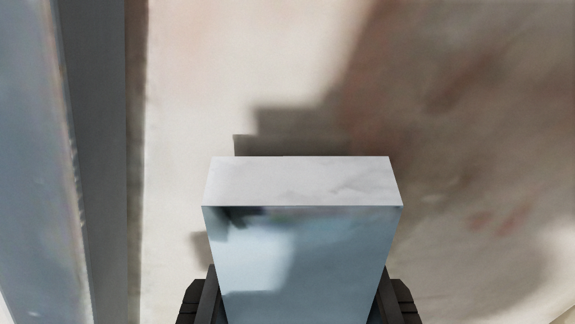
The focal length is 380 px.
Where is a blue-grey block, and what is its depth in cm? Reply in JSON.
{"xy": [310, 237], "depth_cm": 10.2}
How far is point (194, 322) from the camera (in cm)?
11.4
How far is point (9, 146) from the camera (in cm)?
8.7
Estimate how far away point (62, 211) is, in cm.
10.1
